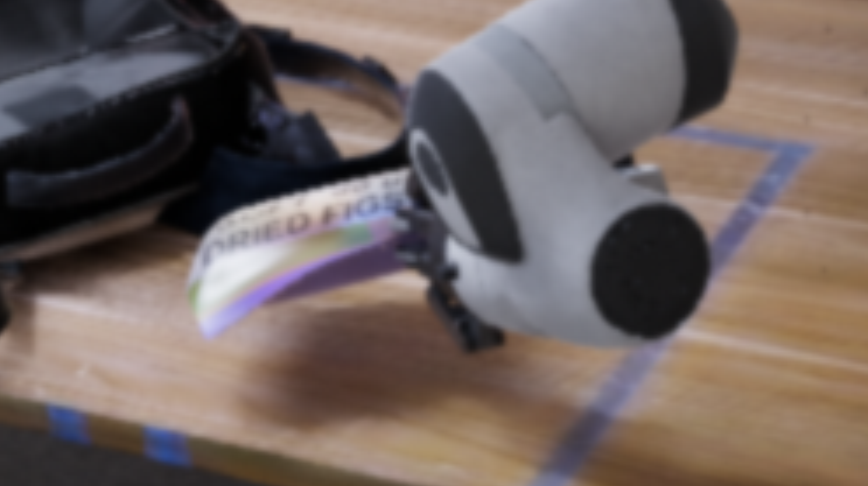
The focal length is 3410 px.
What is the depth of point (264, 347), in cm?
214.9
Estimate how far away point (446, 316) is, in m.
1.99
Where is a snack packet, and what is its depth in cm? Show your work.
Pixel: (236, 249)
Edge pixels: (285, 196), (318, 293)
Size in pixels = sqrt((318 - 285)^2 + (293 - 196)^2) = 102 px
True size: about 6.2 cm
Depth = focal length * true size / size in pixels = 3410 * 6.2 / 102 = 207.3 cm
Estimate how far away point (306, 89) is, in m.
2.49
